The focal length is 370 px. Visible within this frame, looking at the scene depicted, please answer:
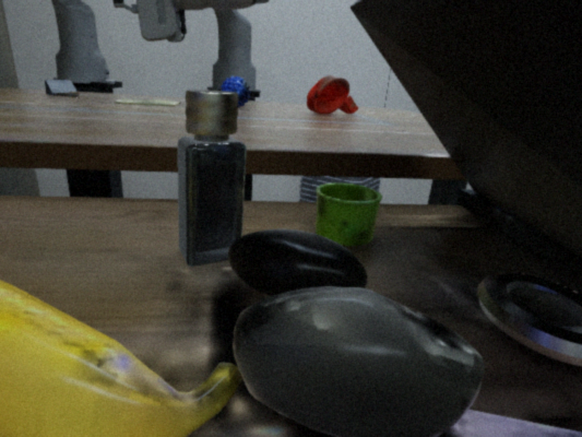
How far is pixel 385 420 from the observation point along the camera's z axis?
98mm

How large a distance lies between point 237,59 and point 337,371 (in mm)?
1267

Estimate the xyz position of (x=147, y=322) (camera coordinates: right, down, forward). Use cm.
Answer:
(-6.7, 4.8, 16.9)

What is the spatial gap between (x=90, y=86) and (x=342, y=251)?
4.167 feet

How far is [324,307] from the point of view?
0.10m

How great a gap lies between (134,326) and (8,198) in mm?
232

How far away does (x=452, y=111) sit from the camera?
0.868ft

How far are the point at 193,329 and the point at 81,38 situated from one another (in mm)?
1286

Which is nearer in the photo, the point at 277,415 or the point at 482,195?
the point at 277,415

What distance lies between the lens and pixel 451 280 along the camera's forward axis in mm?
229

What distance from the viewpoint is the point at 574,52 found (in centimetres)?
13.7

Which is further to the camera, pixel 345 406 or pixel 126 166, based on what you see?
pixel 126 166

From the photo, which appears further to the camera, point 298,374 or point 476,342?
point 476,342

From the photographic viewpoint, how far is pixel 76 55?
44.44 inches

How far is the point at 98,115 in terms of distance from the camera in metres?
0.51

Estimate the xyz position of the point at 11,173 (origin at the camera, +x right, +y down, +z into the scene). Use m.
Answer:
(-1.253, -0.203, 1.603)

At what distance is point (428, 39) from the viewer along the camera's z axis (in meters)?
0.23
